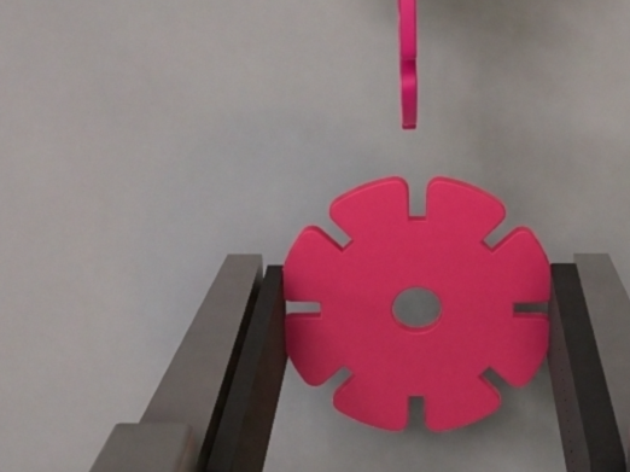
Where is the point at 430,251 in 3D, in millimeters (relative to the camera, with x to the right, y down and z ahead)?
(13, 2, 153)

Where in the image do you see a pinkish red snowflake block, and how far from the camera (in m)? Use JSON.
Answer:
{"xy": [432, 239], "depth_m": 0.152}

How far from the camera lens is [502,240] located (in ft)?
0.500

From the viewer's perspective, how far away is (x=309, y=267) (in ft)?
0.506

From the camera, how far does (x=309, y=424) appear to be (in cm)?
20.1

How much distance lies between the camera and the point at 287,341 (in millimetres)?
158

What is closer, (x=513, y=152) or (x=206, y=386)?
(x=206, y=386)

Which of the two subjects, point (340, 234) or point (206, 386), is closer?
point (206, 386)

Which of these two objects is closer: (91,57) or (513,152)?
(513,152)

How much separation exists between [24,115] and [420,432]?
8.4 cm

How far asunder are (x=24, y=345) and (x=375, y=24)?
0.250ft

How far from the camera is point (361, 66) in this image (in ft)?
0.668

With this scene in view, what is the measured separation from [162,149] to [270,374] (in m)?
0.078

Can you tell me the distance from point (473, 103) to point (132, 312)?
0.063m

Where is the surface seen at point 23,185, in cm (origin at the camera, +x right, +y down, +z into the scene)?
(-4.7, -0.8, 22.1)

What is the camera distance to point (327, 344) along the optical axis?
0.158 m

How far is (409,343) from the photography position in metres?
0.157

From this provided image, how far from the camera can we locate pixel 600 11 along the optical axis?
19.2 cm
